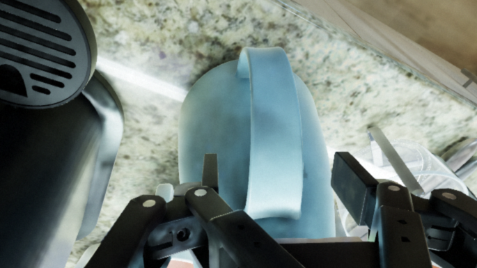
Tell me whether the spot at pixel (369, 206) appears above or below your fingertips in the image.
Below.
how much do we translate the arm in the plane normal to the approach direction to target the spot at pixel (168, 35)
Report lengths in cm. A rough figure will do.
7 cm to the left and 6 cm up.
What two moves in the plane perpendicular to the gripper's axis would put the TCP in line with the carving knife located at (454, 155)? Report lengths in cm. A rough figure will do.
23 cm to the right and 6 cm down.
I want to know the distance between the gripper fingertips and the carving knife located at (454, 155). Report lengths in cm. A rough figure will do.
27 cm.
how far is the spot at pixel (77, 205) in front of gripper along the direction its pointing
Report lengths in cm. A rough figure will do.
8 cm.
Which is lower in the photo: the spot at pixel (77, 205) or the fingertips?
The spot at pixel (77, 205).
